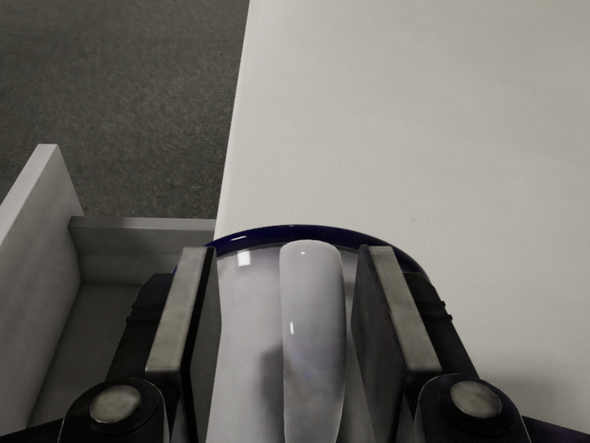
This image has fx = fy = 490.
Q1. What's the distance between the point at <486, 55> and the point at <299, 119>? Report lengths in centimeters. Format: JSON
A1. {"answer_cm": 19.3}

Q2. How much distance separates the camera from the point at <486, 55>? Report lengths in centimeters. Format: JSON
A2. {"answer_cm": 42.3}

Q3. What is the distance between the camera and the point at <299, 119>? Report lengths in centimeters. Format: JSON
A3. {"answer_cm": 34.2}

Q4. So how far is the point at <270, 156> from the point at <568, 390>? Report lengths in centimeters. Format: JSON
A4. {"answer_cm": 20.0}

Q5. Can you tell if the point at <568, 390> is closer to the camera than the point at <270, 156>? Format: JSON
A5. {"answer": true}

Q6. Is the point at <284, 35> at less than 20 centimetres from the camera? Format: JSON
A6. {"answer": false}

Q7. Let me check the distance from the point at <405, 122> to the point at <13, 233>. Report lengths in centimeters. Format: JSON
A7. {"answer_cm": 29.4}

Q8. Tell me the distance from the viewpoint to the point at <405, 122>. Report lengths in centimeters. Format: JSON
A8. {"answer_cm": 34.5}

